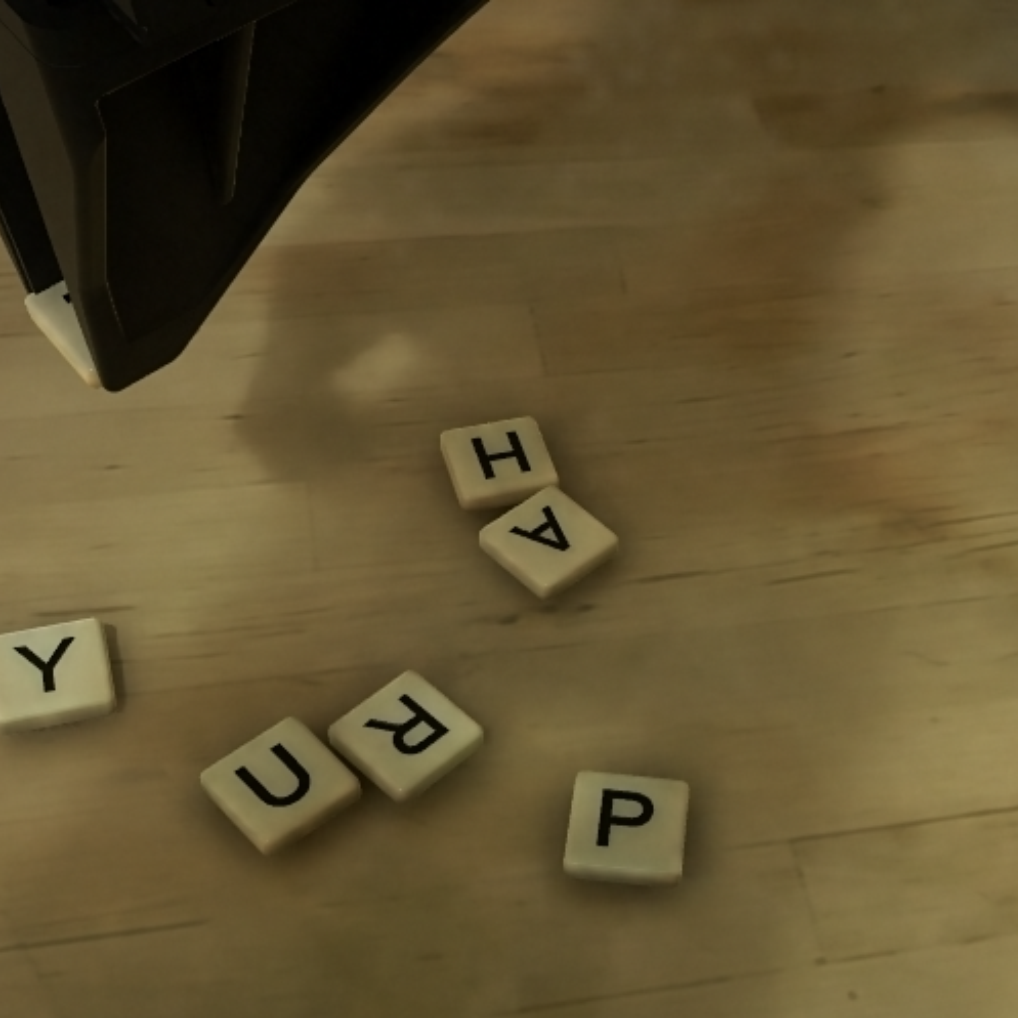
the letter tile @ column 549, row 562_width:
2 centimetres
